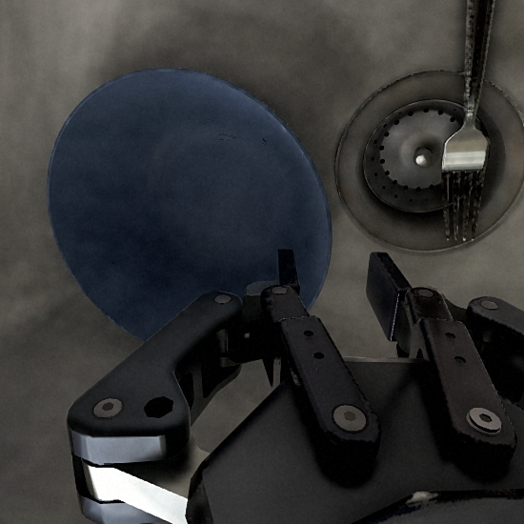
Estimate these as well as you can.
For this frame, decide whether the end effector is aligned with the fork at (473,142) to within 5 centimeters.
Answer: no
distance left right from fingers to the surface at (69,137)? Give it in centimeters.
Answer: left by 13.7 centimeters
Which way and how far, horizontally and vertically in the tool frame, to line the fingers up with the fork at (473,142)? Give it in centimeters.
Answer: right by 9.9 centimeters, up by 4.3 centimeters
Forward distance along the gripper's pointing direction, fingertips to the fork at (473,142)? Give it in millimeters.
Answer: 89 millimeters
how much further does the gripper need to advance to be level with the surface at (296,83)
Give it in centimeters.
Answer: 10.9 centimeters
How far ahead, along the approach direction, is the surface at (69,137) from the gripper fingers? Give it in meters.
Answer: 0.070 meters
